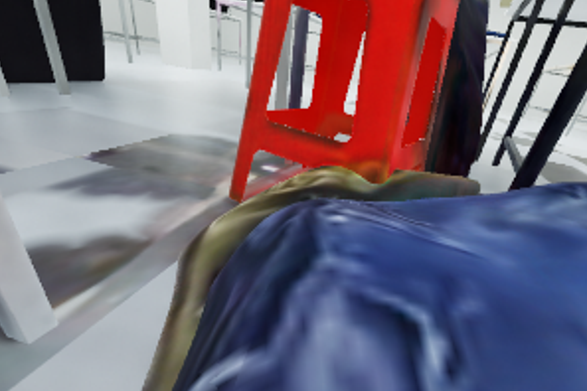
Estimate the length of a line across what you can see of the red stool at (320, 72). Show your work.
Real size ≈ 38.5 cm
Endpoints: (253, 61), (438, 93)
Size in pixels = √((438 - 253)² + (93 - 61)²) = 188 px
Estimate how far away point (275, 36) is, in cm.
51.4
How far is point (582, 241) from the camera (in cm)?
30.7
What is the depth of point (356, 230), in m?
0.257
